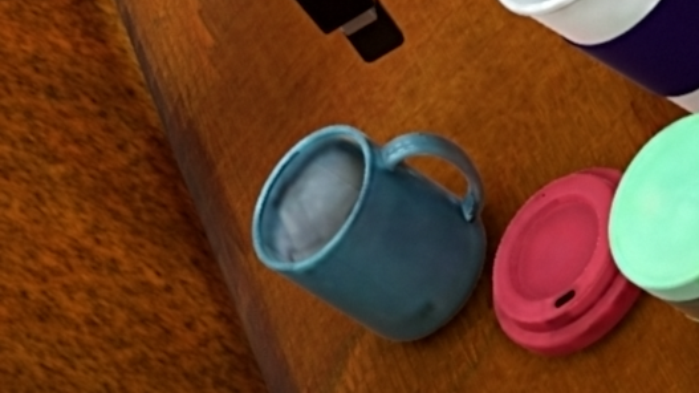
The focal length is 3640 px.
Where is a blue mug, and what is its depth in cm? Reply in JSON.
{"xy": [381, 229], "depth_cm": 173.9}
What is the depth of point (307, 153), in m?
1.789
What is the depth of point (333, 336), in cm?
186.5
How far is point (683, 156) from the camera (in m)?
1.561
